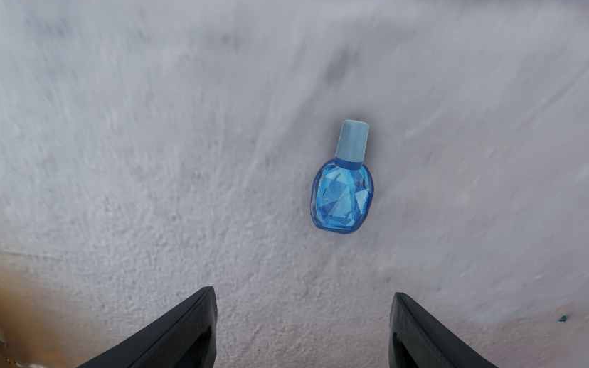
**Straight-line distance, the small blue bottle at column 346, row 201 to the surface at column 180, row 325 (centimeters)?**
9.0

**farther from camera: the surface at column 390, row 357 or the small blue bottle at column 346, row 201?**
small blue bottle at column 346, row 201

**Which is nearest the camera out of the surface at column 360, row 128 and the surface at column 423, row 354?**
surface at column 423, row 354

